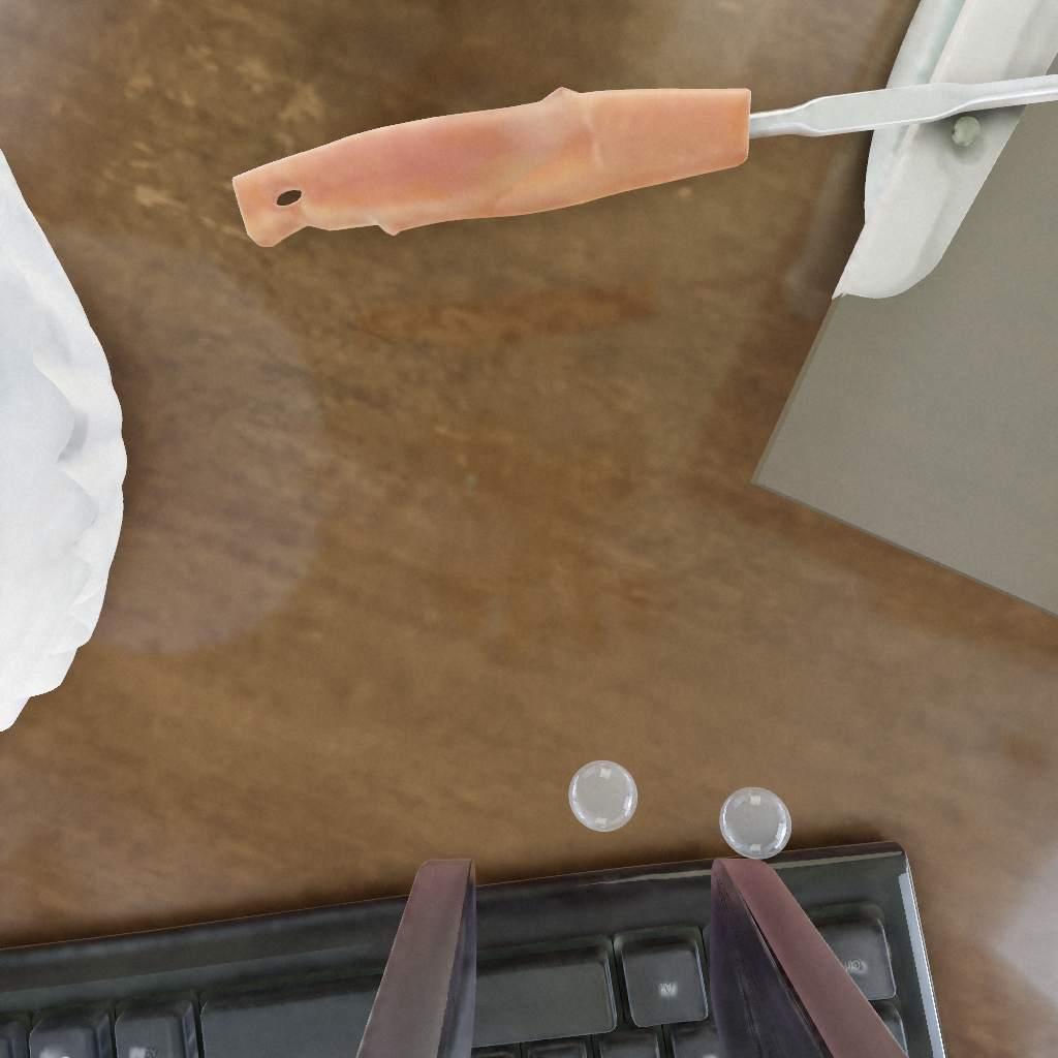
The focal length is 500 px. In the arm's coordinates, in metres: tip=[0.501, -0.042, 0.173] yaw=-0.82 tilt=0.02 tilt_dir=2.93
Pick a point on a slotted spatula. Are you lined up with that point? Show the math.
Slotted spatula: at (411, 163)
Spot straight below the gripper: (561, 697)
Error right in the picture: about -0.032 m
Error up in the picture: about 0.120 m
Picture right, in the arm's axes = (cos(yaw), sin(yaw)) = (cos(-0.82), sin(-0.82)) = (0.682, -0.731)
Picture up, in the arm's axes = (-sin(yaw), cos(yaw)) = (0.731, 0.682)
Move = error right * picture right + error up * picture up = -0.032 * (0.682, -0.731) + 0.120 * (0.731, 0.682) = (0.066, 0.105) m
Target = tip + move = (0.501, -0.042) + (0.066, 0.105) = (0.567, 0.063) m
Distance to move = sqrt(0.066^2 + 0.105^2) = 0.124 m
Lined up (within 0.02 m)? 0.124 >= 0.02, so no
